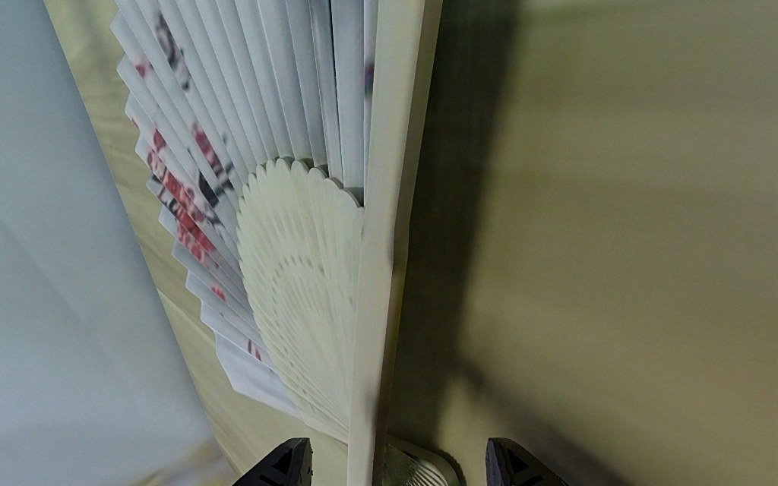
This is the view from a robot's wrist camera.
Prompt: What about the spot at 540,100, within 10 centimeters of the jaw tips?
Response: Yes.

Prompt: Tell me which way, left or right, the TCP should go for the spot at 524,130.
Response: Right.

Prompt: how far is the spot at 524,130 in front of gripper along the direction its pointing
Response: 1.3 centimeters.

